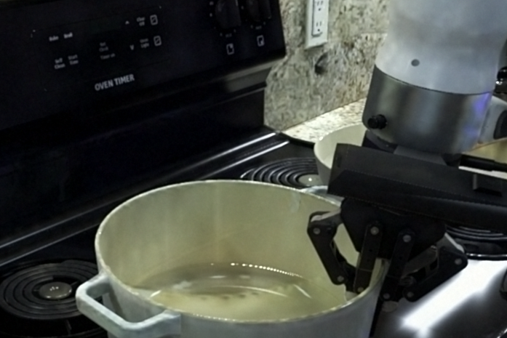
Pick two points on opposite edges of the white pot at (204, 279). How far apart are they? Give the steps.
Real size ≈ 23.2 cm
Edges: (77, 289), (374, 309)
Apparent size = √((374 − 77)² + (309 − 289)²) = 298 px
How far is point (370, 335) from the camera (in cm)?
74.4
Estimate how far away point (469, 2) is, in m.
0.58
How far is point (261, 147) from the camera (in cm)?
139.1
